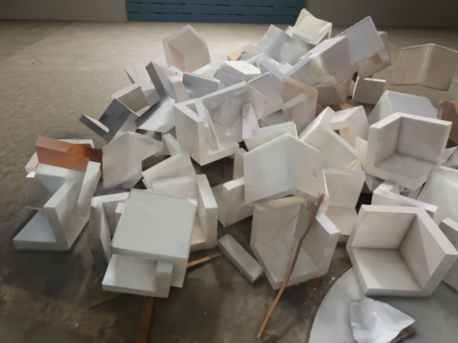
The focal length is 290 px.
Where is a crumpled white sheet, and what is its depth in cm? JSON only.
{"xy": [383, 323], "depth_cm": 62.9}
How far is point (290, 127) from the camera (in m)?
0.826
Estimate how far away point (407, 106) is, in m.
0.996
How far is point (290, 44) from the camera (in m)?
1.519
